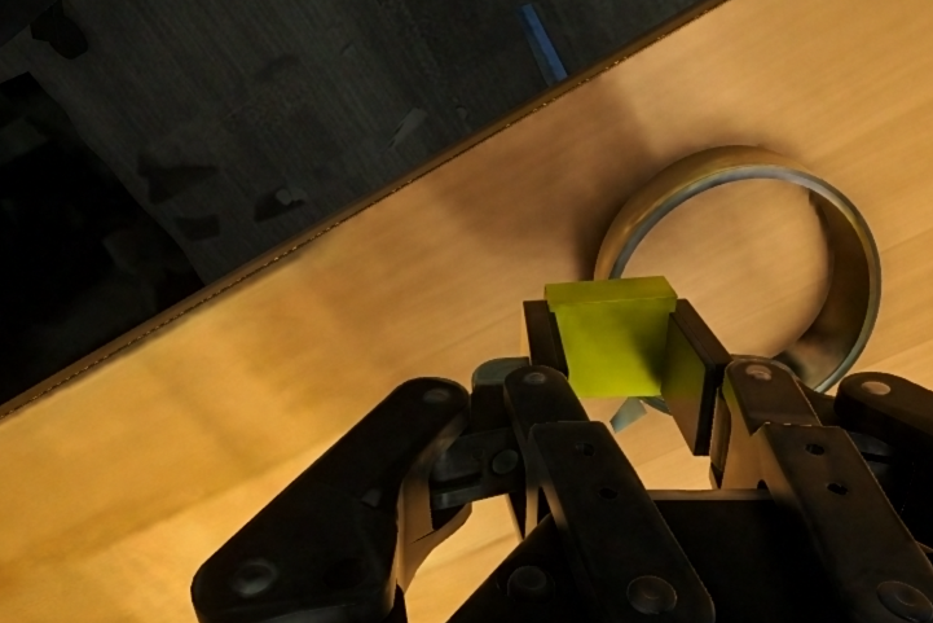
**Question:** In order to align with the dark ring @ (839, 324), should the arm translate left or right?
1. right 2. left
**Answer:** 1

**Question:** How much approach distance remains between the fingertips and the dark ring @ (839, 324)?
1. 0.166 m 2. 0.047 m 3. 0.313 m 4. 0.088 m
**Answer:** 2

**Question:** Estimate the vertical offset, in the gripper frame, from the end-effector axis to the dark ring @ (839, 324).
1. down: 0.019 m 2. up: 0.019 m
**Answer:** 1

